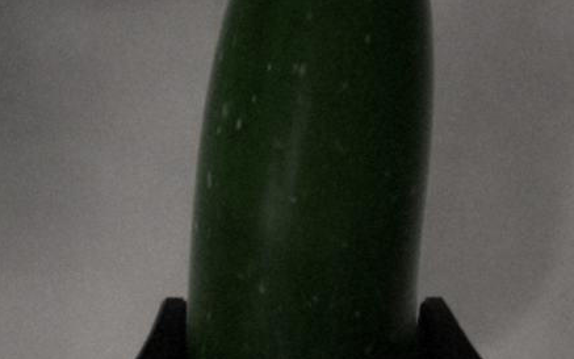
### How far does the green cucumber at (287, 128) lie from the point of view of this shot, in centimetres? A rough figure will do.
11 centimetres

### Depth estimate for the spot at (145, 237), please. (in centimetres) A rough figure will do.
22 centimetres

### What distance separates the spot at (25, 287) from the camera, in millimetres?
226 millimetres

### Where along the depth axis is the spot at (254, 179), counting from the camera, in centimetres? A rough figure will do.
11 centimetres

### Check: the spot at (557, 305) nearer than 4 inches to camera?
No

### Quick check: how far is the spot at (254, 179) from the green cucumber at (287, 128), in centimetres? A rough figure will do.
1 centimetre

